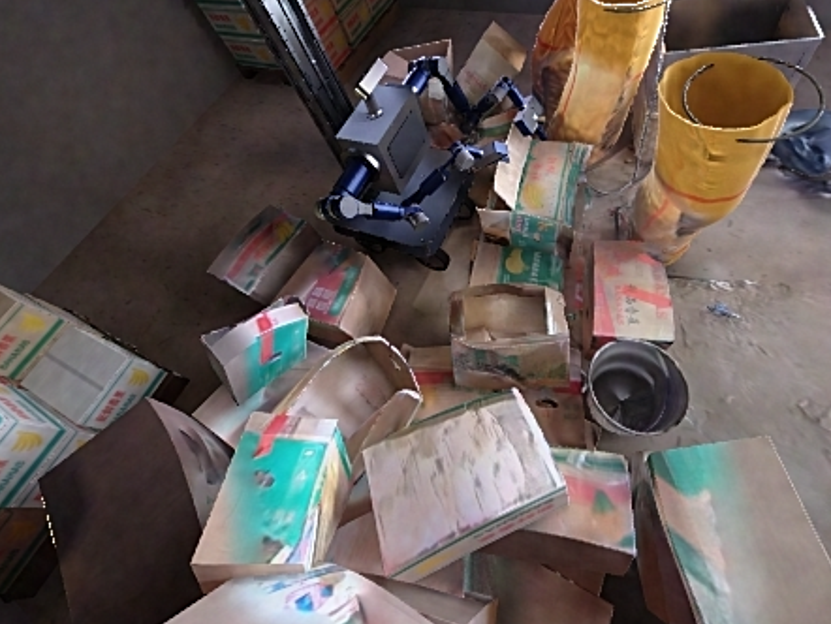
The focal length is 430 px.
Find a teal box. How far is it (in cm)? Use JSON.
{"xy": [282, 508], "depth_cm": 98.4}
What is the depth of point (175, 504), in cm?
110.7
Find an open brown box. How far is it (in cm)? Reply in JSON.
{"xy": [517, 344], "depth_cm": 141.8}
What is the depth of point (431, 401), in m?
1.616
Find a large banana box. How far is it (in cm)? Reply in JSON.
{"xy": [467, 468], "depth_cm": 102.2}
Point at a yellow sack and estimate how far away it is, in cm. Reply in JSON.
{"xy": [739, 94], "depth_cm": 129.8}
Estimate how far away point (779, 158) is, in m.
1.894
